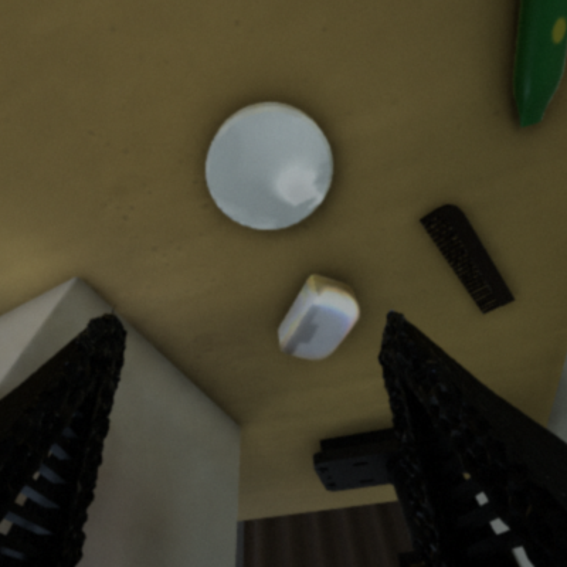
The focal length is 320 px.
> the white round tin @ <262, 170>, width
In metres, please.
Maybe 0.062 m.
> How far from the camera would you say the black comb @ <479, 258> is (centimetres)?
Looks like 20.3 cm.
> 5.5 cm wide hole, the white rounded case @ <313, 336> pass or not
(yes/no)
Yes
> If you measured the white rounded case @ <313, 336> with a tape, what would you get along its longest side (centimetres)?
close to 6.0 cm
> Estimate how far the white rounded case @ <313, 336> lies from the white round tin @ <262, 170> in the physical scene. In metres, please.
~0.114 m
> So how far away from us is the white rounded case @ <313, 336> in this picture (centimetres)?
21.2 cm.
